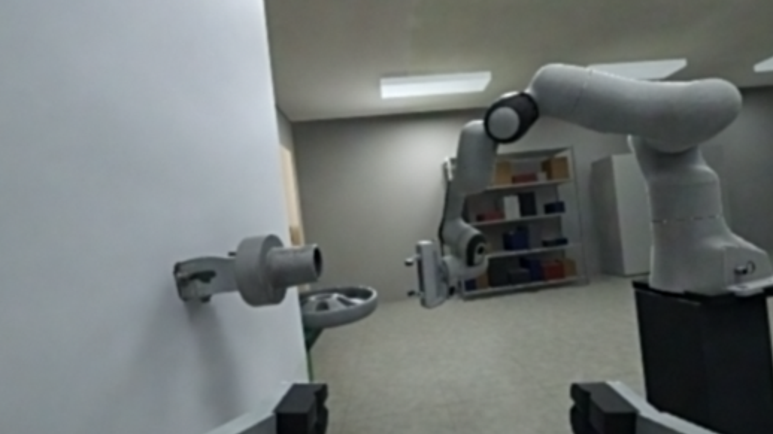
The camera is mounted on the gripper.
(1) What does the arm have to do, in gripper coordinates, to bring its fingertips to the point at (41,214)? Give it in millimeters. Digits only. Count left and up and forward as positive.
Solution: (223, 62, 73)
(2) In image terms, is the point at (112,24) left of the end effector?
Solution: Yes.
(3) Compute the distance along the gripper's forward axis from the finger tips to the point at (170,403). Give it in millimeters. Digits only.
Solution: 142
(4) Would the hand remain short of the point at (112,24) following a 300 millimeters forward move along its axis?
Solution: No.
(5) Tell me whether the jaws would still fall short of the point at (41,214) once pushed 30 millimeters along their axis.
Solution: Yes.
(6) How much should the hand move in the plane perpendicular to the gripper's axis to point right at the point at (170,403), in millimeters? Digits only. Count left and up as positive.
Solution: (213, -92)
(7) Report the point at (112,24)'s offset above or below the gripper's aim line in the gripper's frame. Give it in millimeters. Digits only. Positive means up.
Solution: 209
